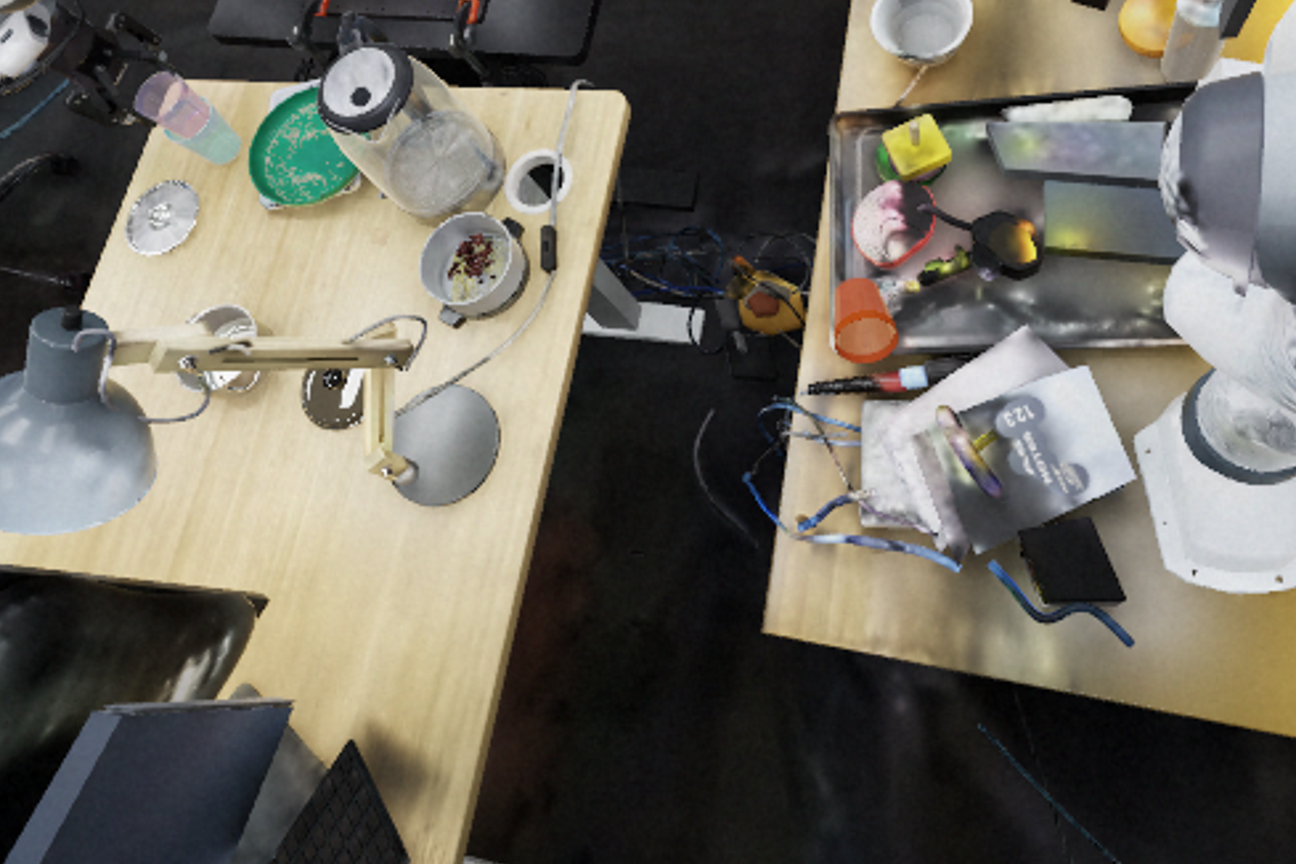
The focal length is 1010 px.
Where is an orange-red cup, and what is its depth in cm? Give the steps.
Location: (854, 329)
Opposite edges: (865, 278), (865, 363)
Size in pixels = 363 - 278 = 85 px
Actual size ~ 10.0 cm
Distance = focal length * actual size / size in pixels = 1010 * 10.0 / 85 = 118.8 cm
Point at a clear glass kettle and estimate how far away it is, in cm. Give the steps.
Location: (451, 170)
Opposite edges: (357, 168), (443, 82)
Size in pixels = sqrt((443 - 357)**2 + (168 - 82)**2) = 122 px
Actual size ~ 14.5 cm
Distance = focal length * actual size / size in pixels = 1010 * 14.5 / 122 = 120.0 cm
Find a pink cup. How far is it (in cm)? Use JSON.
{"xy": [162, 88], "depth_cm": 138.4}
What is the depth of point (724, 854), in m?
1.701
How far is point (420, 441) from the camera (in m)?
1.218
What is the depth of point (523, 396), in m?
1.220
